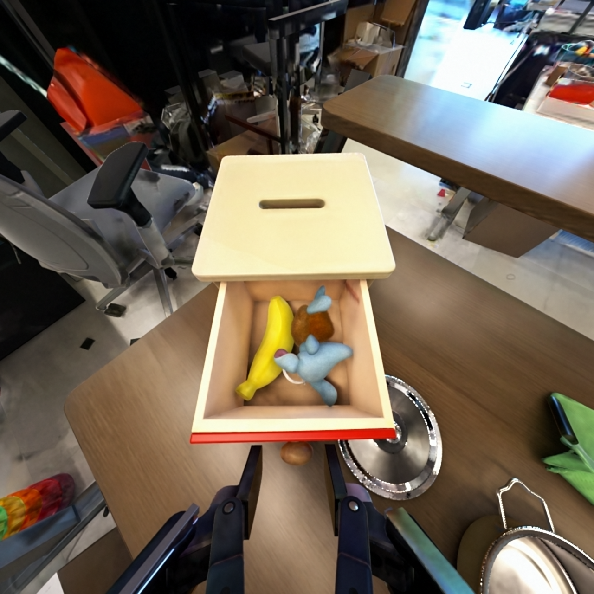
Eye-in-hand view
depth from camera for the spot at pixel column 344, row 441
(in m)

0.178 m

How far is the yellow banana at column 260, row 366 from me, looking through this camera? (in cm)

16.8 cm

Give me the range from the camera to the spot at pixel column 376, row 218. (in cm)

15.6 cm

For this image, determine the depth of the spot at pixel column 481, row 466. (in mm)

172 mm

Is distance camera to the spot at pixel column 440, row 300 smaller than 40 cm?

yes

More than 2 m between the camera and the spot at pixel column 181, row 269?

no

